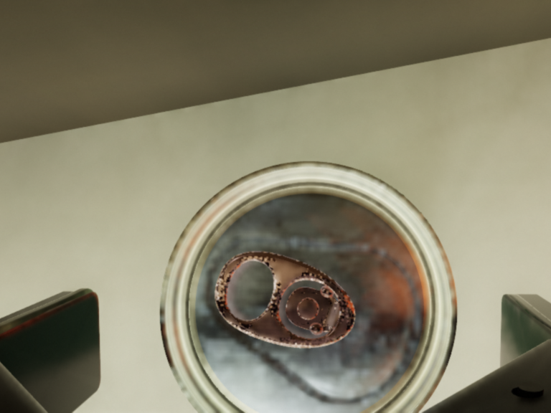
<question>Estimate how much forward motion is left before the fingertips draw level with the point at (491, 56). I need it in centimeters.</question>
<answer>8.0 cm</answer>
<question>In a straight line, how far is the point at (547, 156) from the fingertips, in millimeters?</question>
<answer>118 mm</answer>
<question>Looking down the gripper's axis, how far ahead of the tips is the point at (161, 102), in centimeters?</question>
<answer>6.7 cm</answer>
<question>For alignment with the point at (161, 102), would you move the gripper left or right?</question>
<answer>left</answer>
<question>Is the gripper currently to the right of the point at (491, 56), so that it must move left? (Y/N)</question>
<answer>N</answer>
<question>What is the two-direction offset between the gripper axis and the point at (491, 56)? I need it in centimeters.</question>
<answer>right 6.2 cm, up 7.7 cm</answer>
